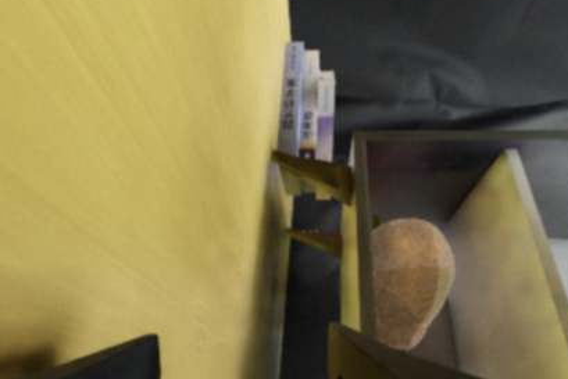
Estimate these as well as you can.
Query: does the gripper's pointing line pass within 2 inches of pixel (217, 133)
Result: no
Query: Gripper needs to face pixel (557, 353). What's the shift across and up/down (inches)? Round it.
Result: Correction is 11 inches right and 6 inches down.
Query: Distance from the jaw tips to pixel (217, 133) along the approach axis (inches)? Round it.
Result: Approx. 6 inches.
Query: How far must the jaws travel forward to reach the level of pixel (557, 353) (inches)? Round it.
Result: Looks like 8 inches.
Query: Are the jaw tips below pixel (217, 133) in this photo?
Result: Yes.
